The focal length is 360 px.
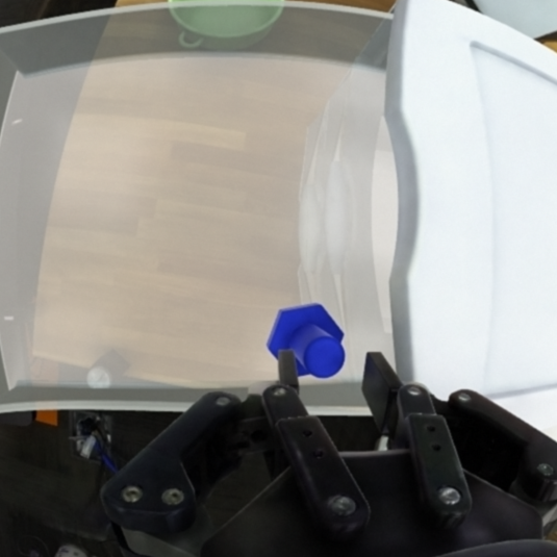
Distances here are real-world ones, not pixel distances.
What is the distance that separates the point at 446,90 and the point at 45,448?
1.516 metres

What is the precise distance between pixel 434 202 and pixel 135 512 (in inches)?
6.70

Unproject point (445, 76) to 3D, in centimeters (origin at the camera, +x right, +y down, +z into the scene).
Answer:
(9.1, -11.1, 16.3)

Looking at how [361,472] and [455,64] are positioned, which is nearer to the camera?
[361,472]

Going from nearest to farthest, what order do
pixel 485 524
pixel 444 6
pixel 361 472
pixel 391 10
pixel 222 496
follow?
pixel 485 524, pixel 361 472, pixel 444 6, pixel 391 10, pixel 222 496

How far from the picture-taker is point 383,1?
47.9cm

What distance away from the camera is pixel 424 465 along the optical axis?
75 mm

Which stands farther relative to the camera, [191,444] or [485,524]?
[191,444]

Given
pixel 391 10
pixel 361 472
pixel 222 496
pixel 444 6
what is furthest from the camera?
pixel 222 496

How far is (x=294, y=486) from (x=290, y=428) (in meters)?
0.017

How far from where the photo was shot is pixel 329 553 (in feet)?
0.189

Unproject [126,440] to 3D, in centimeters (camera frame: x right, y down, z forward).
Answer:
(-54.0, 57.1, 111.8)

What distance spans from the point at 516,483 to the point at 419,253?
10.9 centimetres

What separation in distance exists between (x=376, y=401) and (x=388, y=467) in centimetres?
6.0

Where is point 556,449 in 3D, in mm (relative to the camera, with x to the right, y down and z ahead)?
(87, 48, 80)

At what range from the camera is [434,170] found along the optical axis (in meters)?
0.162

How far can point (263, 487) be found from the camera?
1.198 meters

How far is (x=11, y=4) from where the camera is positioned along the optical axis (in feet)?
3.228

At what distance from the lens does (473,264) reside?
0.167m

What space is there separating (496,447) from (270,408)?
3.06 inches

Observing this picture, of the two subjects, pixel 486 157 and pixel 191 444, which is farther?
pixel 486 157

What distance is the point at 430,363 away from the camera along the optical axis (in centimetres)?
16.5

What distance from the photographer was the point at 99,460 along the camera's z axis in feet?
3.612
